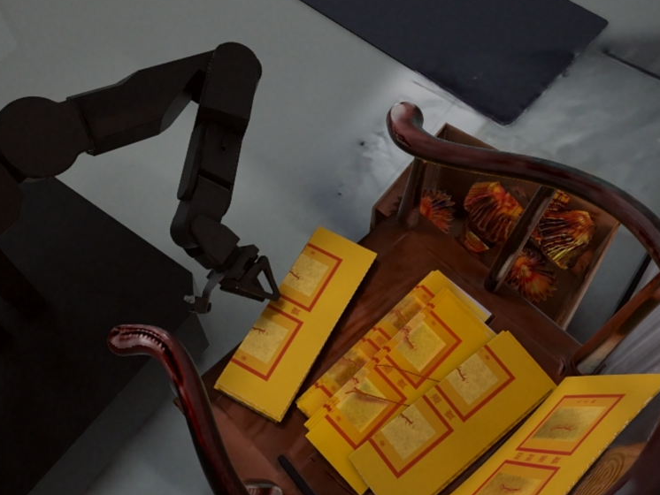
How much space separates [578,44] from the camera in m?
2.074

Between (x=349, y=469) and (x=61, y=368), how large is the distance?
2.130 ft

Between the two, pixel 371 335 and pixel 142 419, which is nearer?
pixel 371 335

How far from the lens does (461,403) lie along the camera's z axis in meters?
1.029

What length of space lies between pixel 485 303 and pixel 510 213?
39.1 centimetres

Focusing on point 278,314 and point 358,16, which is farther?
point 358,16

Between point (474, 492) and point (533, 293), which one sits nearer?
point (474, 492)

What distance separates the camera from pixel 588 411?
0.907 metres

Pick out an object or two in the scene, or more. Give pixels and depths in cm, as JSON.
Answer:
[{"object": "orange paper lotus", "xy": [487, 220], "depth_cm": 145.6}, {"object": "yellow sheet", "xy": [320, 302], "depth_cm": 110.9}, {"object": "yellow sheets", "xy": [342, 431], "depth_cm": 99.8}]

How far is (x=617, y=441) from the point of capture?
94.6cm

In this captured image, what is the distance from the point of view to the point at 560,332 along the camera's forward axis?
1.108 meters

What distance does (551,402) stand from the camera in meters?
1.024

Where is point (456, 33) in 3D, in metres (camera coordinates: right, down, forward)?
(0.409, -0.692, 2.095)

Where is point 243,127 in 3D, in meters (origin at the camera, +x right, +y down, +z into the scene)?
(-0.146, -0.203, 1.100)

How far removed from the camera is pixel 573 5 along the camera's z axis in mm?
2163

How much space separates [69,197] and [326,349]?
2.525ft

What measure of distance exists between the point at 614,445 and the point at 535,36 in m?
1.514

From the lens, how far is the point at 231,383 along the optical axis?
1038mm
